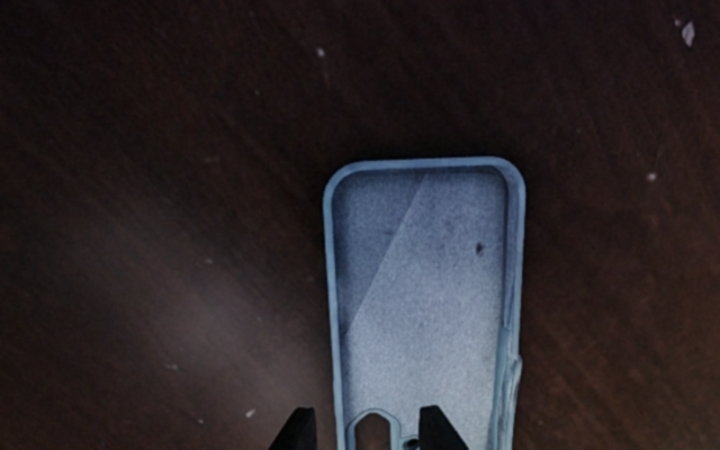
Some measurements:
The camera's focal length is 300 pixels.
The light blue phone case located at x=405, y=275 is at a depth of 12 centimeters.
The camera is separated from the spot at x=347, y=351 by 13 centimeters.
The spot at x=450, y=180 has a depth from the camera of 12 centimeters.
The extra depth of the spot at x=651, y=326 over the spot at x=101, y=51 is 3 centimeters.
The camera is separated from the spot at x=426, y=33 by 11 centimeters.
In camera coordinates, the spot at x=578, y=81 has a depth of 12 centimeters.
